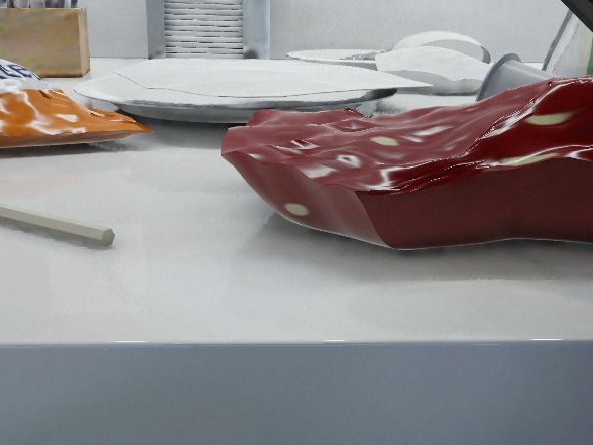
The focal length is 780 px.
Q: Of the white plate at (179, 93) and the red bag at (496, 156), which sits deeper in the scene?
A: The white plate.
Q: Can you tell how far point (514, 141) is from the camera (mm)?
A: Its depth is about 243 millimetres.
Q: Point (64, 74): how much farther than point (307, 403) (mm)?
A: About 499 millimetres further away.
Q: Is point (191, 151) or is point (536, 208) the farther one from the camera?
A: Point (191, 151) is further.
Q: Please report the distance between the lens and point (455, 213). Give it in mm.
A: 235 millimetres, roughly.
